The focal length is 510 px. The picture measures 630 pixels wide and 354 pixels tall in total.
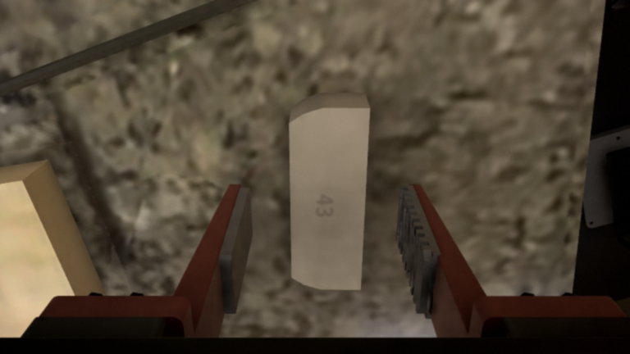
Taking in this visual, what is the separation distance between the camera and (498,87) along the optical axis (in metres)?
0.171

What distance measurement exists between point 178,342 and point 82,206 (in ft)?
0.419

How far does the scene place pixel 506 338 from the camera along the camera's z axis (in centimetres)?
8.2

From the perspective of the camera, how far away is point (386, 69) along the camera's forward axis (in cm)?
16.8

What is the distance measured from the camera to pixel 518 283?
0.666 ft

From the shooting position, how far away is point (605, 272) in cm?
96.5

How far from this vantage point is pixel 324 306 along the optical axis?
20.8cm

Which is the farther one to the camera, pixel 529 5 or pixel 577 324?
pixel 529 5

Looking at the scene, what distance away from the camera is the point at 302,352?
0.259 ft

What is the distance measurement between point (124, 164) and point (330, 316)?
0.101 metres

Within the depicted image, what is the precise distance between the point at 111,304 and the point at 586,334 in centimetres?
8.4

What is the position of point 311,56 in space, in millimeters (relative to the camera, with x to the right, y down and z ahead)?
(-1, -39, 167)

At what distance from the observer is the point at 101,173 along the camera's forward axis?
0.605 ft

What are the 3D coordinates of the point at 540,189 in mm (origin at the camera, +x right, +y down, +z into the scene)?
(82, 5, 186)

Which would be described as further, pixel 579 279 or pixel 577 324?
pixel 579 279

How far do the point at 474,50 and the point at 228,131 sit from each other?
86mm

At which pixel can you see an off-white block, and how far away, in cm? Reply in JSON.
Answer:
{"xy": [343, 134], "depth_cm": 15.8}

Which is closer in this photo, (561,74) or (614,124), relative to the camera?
(561,74)

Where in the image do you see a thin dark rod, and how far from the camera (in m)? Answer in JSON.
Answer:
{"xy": [69, 62], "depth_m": 0.163}
